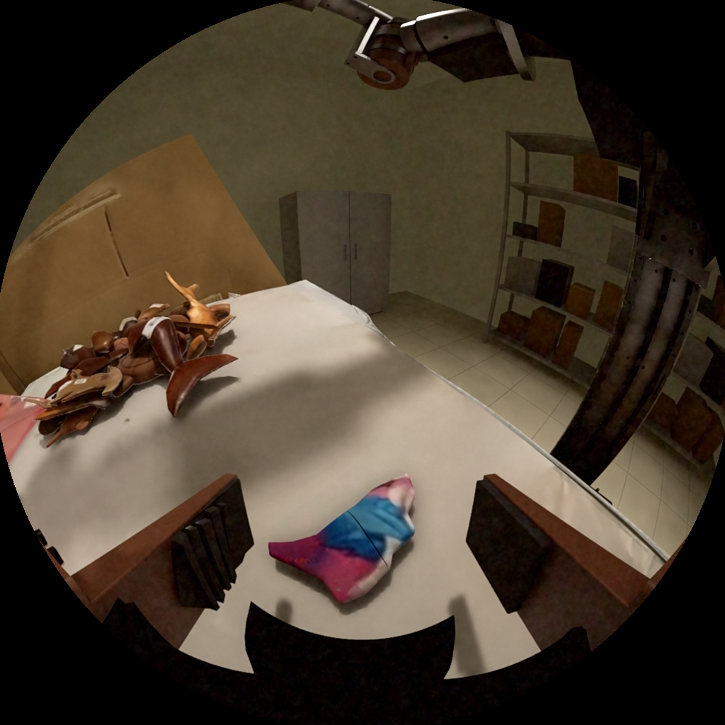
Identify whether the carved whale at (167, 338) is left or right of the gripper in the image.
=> left
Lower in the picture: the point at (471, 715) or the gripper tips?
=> The point at (471, 715).
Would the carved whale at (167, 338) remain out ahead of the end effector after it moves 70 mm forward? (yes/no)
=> Yes.
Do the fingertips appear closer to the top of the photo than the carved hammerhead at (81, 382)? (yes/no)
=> No.
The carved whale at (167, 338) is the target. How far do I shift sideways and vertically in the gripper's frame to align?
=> 202 mm to the left / 73 mm up.
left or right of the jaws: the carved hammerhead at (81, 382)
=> left
